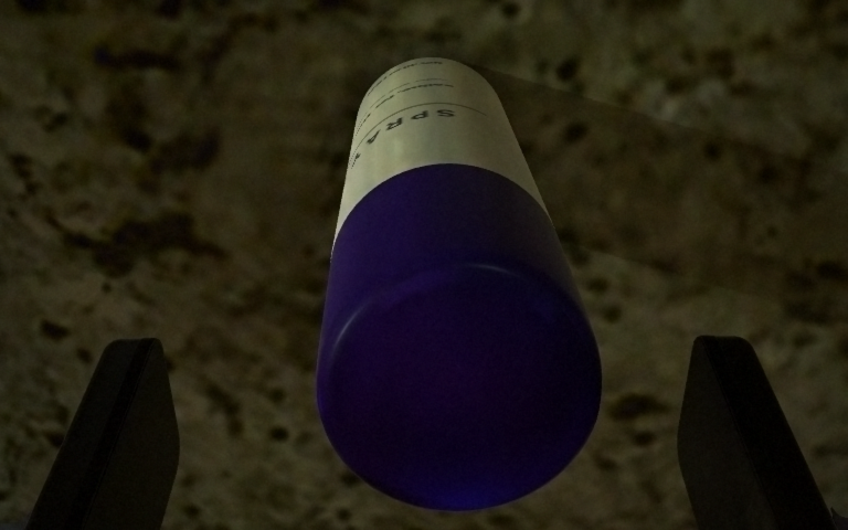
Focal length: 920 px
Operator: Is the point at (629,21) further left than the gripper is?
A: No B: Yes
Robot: A: No
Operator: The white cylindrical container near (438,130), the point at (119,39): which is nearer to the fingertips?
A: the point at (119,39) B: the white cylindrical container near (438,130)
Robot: B: the white cylindrical container near (438,130)
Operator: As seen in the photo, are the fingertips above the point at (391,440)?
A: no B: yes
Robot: B: yes
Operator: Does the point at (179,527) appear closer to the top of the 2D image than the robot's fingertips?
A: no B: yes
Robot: A: no
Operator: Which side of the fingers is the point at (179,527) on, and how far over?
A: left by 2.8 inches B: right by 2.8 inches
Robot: A: left by 2.8 inches
